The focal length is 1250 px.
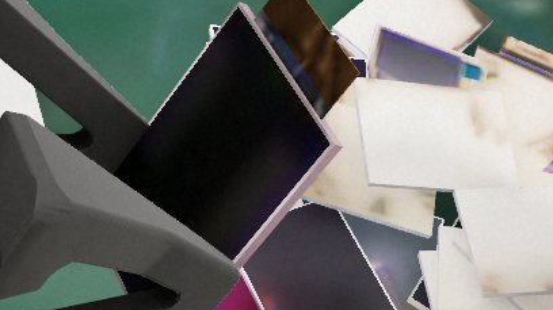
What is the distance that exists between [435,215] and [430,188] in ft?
0.068

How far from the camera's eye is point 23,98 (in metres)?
0.451

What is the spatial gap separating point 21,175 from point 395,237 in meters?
0.283

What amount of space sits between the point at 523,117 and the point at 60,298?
202 mm

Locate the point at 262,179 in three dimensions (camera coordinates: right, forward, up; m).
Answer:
(-0.003, 0.249, -0.005)

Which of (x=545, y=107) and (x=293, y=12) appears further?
(x=545, y=107)

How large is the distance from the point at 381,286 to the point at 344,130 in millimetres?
61

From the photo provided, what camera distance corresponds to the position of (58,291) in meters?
0.416

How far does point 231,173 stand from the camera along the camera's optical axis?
0.256 m

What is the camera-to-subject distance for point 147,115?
464mm

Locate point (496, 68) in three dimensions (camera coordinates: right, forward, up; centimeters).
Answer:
(9.1, 51.2, 3.6)

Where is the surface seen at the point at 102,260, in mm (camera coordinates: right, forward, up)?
(-29, 207, -18)

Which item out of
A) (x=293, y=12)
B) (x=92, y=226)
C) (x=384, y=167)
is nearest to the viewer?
(x=92, y=226)

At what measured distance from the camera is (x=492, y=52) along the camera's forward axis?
0.517 m

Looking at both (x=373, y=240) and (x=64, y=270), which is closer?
(x=64, y=270)

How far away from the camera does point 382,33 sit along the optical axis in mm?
494

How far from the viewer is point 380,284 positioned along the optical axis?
43.1 cm

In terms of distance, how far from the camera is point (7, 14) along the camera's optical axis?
240 mm

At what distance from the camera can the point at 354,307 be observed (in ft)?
1.393

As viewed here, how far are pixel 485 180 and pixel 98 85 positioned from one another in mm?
233

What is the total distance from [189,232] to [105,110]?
0.045 metres

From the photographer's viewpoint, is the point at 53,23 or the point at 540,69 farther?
the point at 540,69

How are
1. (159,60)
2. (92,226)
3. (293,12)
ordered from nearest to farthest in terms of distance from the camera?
(92,226) < (293,12) < (159,60)
